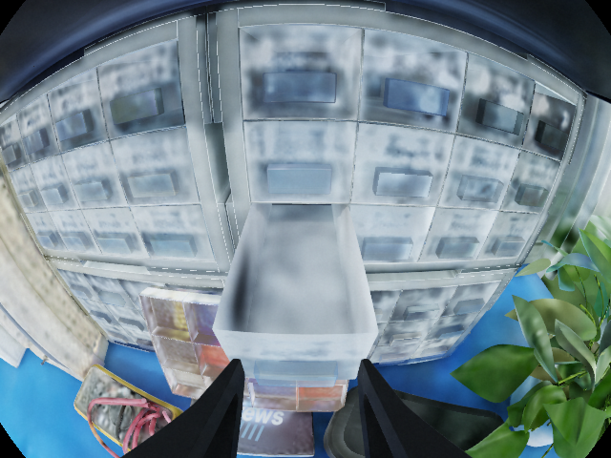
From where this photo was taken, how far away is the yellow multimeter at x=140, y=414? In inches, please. 7.2 inches
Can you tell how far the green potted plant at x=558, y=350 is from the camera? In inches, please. 6.2 inches
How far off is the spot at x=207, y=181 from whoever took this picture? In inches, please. 5.6 inches
